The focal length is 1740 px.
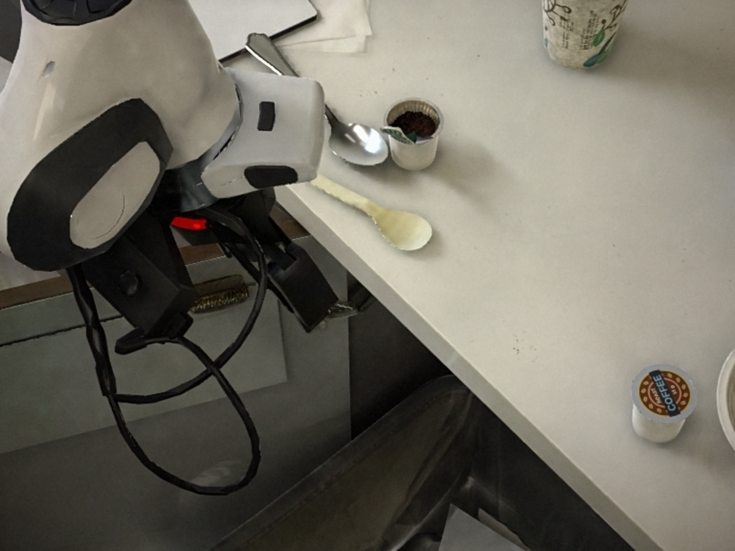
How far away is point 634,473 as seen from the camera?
4.345 ft

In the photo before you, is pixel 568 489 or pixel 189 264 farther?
pixel 568 489

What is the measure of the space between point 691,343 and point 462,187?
23.5 cm

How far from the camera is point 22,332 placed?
1.492m

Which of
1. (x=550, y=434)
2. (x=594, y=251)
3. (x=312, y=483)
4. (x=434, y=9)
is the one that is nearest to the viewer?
(x=550, y=434)

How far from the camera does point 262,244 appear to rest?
111.6 cm

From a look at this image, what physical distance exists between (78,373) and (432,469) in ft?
1.315

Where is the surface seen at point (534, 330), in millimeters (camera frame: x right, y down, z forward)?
(134, 44, 1393)

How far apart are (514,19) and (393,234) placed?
260mm

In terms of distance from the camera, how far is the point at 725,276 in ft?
4.657

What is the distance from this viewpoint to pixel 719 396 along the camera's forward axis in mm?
1297

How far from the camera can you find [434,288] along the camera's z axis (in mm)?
1415

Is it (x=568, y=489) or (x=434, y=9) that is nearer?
(x=434, y=9)

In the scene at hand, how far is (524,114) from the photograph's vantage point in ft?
4.957

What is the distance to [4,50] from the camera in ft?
6.294

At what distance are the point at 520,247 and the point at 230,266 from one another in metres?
0.253

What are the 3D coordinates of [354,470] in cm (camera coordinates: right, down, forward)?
(-1.3, 19.3, 172.3)
